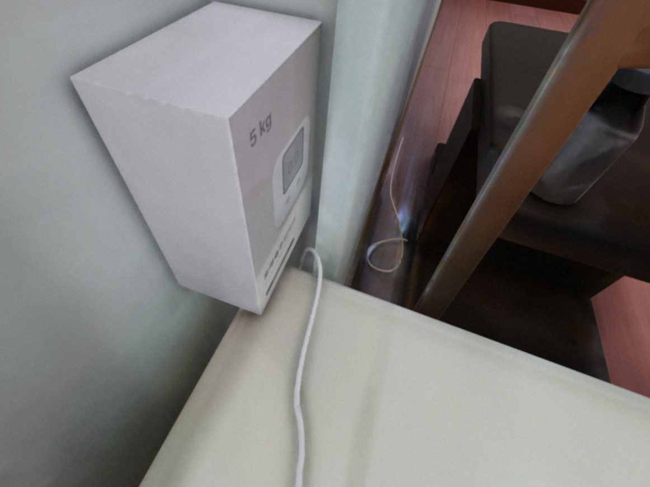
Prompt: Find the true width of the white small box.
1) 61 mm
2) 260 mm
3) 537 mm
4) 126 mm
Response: 4)

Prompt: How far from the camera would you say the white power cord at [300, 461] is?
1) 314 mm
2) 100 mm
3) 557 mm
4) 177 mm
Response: 4)

